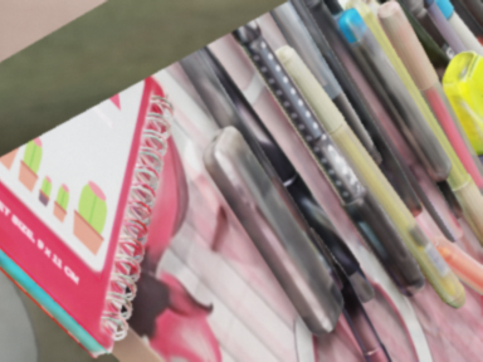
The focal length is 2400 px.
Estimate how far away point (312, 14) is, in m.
0.94
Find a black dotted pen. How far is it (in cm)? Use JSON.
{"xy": [323, 156], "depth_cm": 91.1}
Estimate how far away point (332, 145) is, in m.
0.91
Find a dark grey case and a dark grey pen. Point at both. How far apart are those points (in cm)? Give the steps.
Dark grey case: pixel (234, 161), depth ≈ 85.1 cm
Dark grey pen: pixel (190, 68), depth ≈ 85.4 cm
Difference in the image plane ≈ 3.7 cm
Depth difference = 85.4 - 85.1 = 0.3 cm
Straight-line distance = sqrt(difference in the image plane^2 + depth difference^2) = sqrt(3.7^2 + 0.3^2) = 3.7 cm
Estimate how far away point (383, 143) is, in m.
0.95
